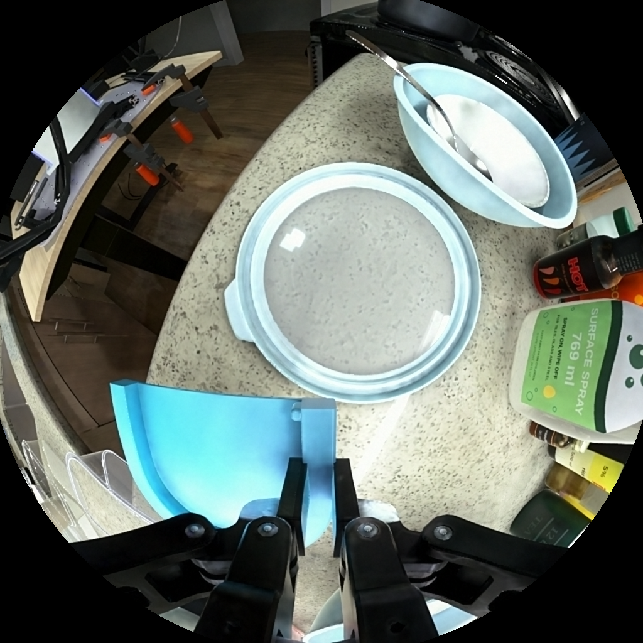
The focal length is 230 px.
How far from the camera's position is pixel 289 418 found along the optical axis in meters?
0.09

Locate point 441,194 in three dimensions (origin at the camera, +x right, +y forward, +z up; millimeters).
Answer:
(111, 173, 118)

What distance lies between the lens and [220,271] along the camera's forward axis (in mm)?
174

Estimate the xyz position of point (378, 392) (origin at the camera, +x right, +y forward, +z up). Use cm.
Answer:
(4.2, 16.1, -5.2)

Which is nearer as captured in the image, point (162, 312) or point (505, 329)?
point (505, 329)

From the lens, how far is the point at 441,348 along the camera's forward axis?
0.518ft

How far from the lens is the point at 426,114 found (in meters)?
0.15

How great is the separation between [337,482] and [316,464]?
15 millimetres

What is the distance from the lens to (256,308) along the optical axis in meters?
0.16

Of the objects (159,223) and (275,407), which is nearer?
(275,407)

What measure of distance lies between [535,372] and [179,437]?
0.813 feet

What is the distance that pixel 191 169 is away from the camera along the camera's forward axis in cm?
109.4

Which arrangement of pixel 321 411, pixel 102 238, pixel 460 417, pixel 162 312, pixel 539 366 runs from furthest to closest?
pixel 162 312
pixel 102 238
pixel 460 417
pixel 539 366
pixel 321 411

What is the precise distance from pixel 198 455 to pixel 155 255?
67.1 cm

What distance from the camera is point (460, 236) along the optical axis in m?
0.16

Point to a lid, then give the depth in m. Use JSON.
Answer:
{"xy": [381, 318], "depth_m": 0.166}

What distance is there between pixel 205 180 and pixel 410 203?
140.9 cm

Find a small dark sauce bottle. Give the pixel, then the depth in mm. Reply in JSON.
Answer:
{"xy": [571, 280], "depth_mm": 115}

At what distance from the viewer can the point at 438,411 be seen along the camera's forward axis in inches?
6.49
